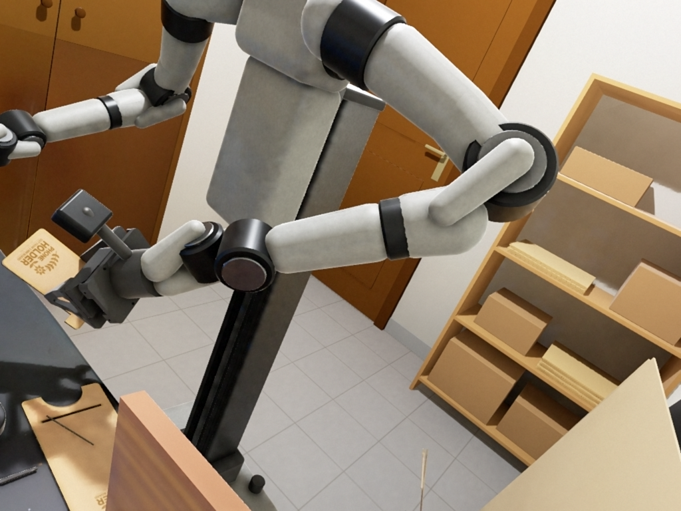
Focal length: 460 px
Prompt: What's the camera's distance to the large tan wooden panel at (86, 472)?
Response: approximately 0.51m

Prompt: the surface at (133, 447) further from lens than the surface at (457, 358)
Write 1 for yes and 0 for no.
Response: 0

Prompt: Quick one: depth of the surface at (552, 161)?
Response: approximately 0.43m

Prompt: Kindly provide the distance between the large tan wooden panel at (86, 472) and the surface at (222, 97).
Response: approximately 1.94m

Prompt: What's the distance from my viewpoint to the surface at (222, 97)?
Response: approximately 2.16m

